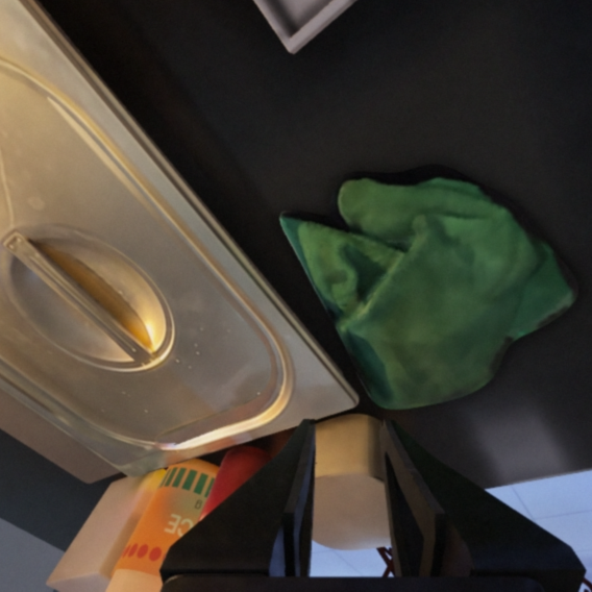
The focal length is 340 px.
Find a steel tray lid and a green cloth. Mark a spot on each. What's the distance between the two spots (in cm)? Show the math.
Steel tray lid: pixel (76, 246), depth ≈ 23.0 cm
Green cloth: pixel (416, 264), depth ≈ 21.0 cm
Offset across the image ≈ 22.6 cm
Depth offset = 23.0 - 21.0 = 2.0 cm
Distance = sqrt(offset across the image^2 + depth offset^2) = sqrt(22.6^2 + 2.0^2) = 22.7 cm
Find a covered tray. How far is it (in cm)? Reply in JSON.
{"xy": [223, 418], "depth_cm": 29.4}
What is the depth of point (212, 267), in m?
0.209
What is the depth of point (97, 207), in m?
0.204
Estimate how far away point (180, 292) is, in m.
0.230
